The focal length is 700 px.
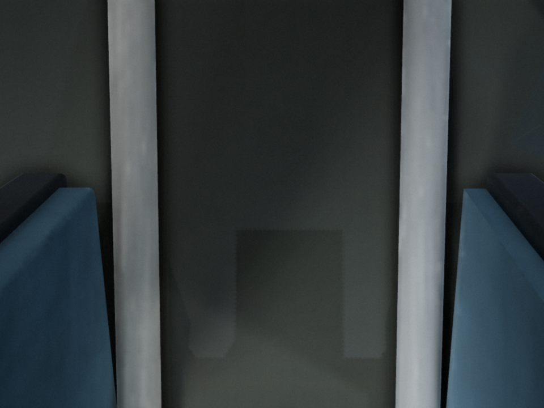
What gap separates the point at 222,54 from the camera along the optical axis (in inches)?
3.15

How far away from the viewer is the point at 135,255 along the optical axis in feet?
0.239

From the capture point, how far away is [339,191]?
7.8cm

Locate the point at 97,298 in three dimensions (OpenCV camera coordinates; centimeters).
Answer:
(-1.6, 0.9, 6.7)

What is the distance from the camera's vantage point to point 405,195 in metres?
0.073

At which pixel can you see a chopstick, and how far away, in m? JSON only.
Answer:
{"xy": [143, 309], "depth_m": 0.073}

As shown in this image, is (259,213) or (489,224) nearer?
(489,224)

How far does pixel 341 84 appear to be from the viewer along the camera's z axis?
3.11 inches

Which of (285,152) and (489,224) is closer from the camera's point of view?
(489,224)

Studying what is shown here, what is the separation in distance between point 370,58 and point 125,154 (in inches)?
1.16

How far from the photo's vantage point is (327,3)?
0.263ft

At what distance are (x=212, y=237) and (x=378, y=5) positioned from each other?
3.2 cm

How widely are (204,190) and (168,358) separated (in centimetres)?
1.9

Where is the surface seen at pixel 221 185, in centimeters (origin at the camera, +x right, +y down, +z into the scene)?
(-0.6, -0.2, 7.8)

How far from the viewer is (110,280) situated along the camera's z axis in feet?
0.255

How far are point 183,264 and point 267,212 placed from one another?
0.036 ft

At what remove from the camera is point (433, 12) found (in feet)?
0.242
